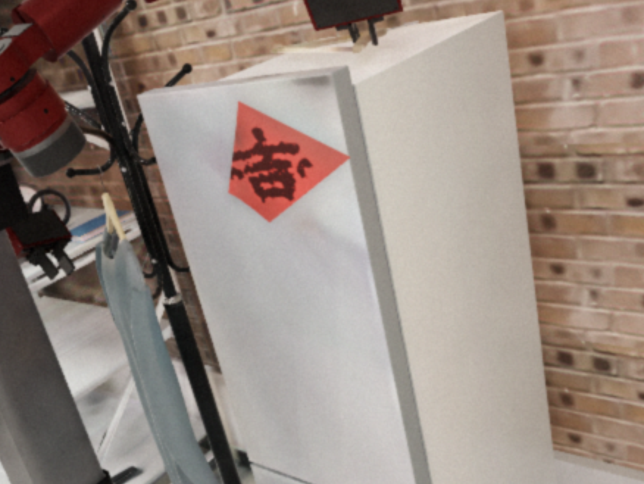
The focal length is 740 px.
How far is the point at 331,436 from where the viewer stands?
4.678 feet

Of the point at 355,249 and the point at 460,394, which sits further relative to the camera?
the point at 460,394

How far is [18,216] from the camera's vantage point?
4.237 feet

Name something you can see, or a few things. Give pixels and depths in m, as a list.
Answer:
- hanging blue-grey garment (191, 474): 1.625 m
- red paper decoration (284, 156): 1.188 m
- fridge (353, 393): 1.334 m

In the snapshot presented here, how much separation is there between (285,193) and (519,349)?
0.726m

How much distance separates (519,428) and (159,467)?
1.389 m

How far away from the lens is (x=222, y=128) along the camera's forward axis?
1.249 metres

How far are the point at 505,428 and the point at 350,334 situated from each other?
1.801 feet

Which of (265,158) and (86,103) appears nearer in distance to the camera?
(265,158)

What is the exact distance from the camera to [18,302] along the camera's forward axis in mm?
1370

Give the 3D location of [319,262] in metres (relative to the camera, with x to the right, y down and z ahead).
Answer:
(-0.004, 0.035, 1.245)

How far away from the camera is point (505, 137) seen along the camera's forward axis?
1.521m

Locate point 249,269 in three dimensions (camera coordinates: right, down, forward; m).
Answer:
(-0.135, 0.052, 1.364)

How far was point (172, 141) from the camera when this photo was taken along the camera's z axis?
4.398ft

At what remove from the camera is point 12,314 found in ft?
4.467

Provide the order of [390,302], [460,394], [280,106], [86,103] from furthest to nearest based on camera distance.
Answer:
1. [86,103]
2. [460,394]
3. [390,302]
4. [280,106]

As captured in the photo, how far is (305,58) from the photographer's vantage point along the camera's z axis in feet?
4.939

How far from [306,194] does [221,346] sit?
0.474m
